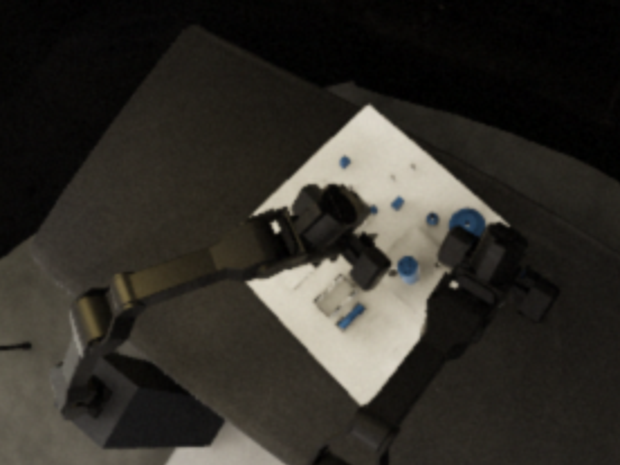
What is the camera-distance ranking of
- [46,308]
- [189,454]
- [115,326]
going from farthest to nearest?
[46,308]
[189,454]
[115,326]

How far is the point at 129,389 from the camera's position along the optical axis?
3.674 feet

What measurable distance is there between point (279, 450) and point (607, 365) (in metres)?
0.56

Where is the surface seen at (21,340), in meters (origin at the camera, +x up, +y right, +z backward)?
(-0.371, -1.022, -2.079)

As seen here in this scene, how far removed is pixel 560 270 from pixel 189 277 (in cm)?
59.5

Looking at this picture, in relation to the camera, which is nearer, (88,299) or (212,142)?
(88,299)

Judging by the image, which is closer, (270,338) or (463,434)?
(463,434)

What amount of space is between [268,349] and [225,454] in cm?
62.7

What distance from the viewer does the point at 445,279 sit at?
2.552 feet

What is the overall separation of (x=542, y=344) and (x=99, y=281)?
819 mm

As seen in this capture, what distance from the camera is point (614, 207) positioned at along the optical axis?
1718mm

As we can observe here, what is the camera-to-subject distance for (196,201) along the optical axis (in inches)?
47.12

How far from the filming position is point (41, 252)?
4.120 ft

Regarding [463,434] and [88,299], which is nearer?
[88,299]

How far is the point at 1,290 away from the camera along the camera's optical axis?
2.16 meters

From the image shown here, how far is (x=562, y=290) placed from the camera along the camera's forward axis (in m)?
0.98

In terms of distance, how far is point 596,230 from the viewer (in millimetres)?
1713

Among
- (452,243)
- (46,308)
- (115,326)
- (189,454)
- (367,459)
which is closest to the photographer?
(115,326)

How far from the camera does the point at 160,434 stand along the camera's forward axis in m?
1.29

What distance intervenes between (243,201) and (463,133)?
971 millimetres

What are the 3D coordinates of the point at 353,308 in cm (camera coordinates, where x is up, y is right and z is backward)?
(-12.6, 7.2, -104.4)

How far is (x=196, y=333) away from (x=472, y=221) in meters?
0.52

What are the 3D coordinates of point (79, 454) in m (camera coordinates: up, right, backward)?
(-0.710, -0.757, -1.900)
